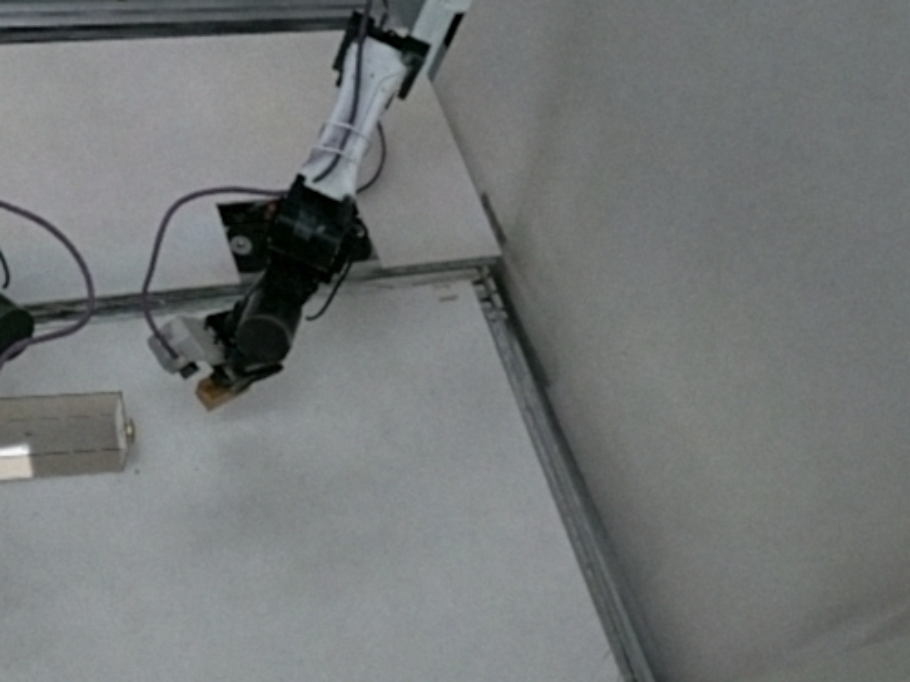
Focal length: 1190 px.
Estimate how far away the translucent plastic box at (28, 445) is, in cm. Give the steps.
Actual span ≈ 9.1 cm
Opposite edges: (25, 397), (31, 477)
Span in the image = √((31 - 25)² + (477 - 397)²) = 80 px
Distance from the camera = focal length · actual span / span in the image = 1190 · 9.1 / 80 = 135.4 cm
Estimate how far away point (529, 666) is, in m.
1.425
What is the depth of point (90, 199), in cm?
158.6
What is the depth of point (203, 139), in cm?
168.8
